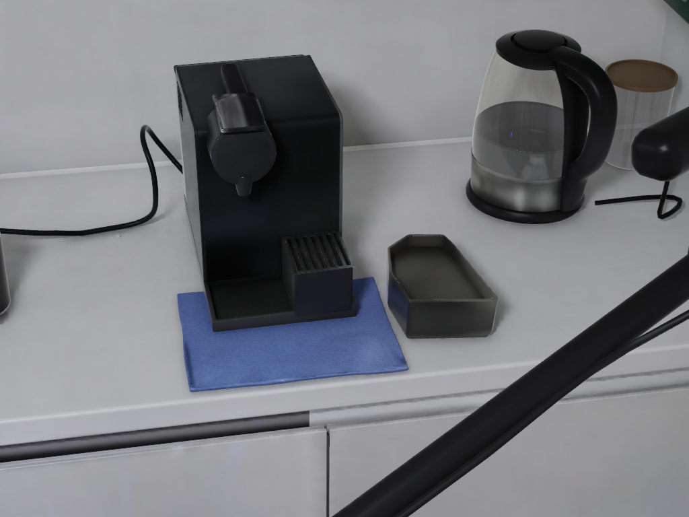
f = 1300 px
How far away does the dark grey tray seen at (430, 288) sit from the point where this was shot in metres? Leave out the unit. Answer: 1.58
depth from camera for the black coffee machine seen at (285, 108)
In metres, please. Leave out the unit. Answer: 1.55
From this vantage point, how far off is the glass kettle seen at (510, 159) in metres? Leave out the unit. Answer: 1.75
How much is the distance from the glass kettle seen at (510, 159) to the dark grey tray seen at (430, 288) in metres? Leave out the unit. Answer: 0.27
Is the spot at pixel (426, 225) or the blue cloth seen at (339, 341) the nearer one? Answer: blue cloth seen at (339, 341)
What's the distance to the spot at pixel (361, 290) from the camera position in metres? Leave out the unit. Answer: 1.64
